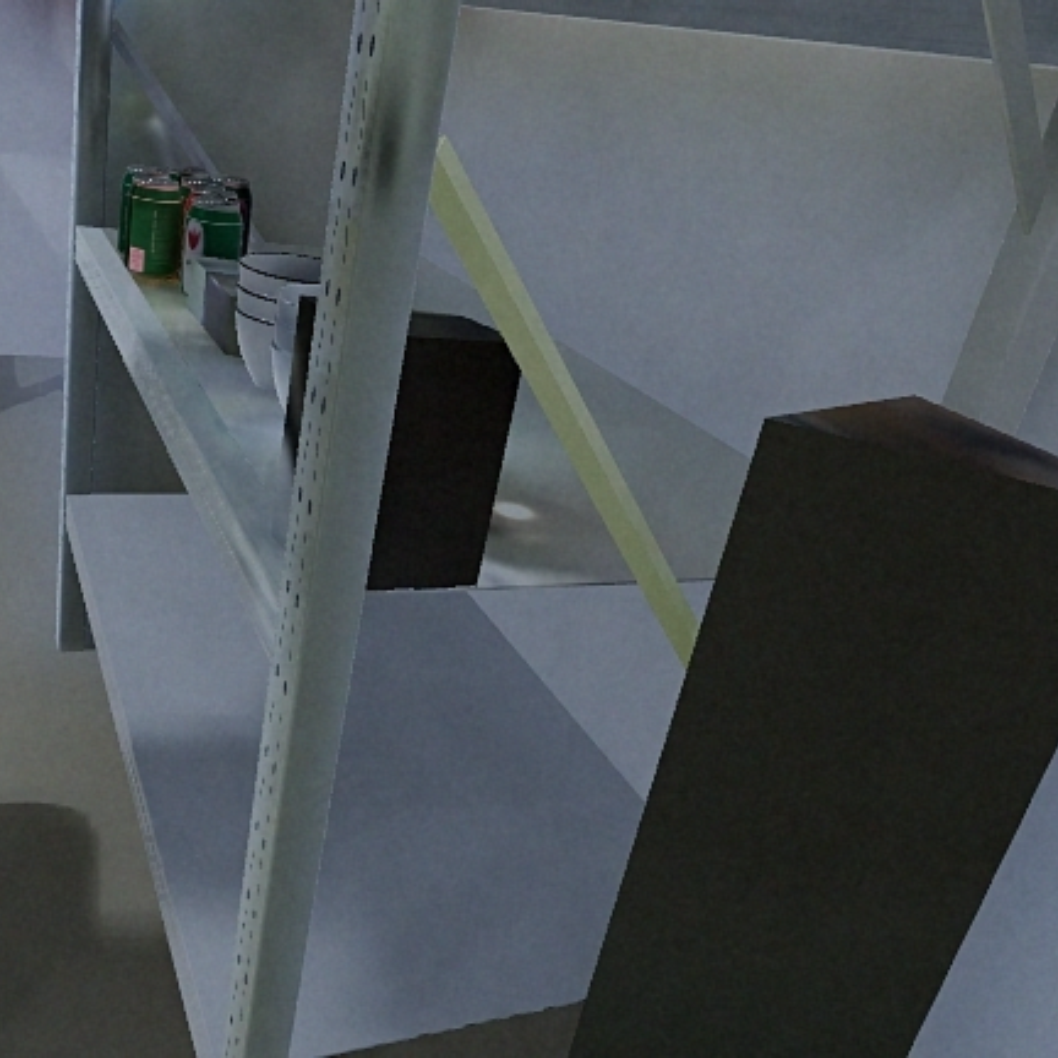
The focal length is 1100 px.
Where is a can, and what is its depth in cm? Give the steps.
Position in the image: (143, 211)
Opposite edges: (149, 278), (155, 176)
Apparent size = √((155 - 149)² + (278 - 176)²) = 102 px
Physical size ≈ 12.0 cm
Distance from the camera = focal length · physical size / apparent size = 1100 · 12.0 / 102 = 129.4 cm
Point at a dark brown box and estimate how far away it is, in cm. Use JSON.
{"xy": [966, 669], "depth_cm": 57.9}
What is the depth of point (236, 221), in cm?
125.2
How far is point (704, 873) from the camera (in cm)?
67.2
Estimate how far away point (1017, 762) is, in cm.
58.7
